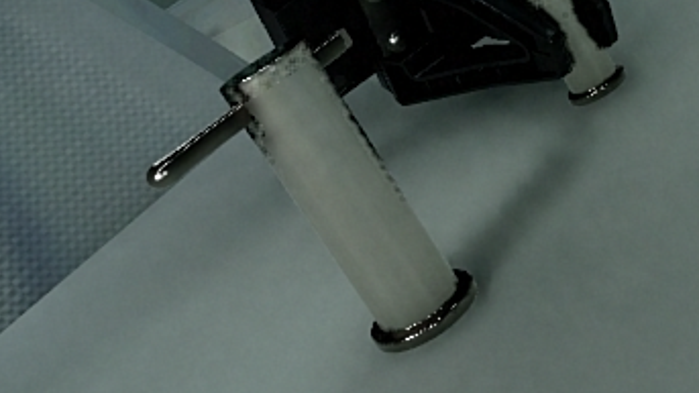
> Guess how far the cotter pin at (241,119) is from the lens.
203 mm
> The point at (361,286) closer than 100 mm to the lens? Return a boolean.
false
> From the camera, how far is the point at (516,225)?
241 mm
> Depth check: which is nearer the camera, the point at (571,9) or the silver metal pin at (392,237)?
the silver metal pin at (392,237)
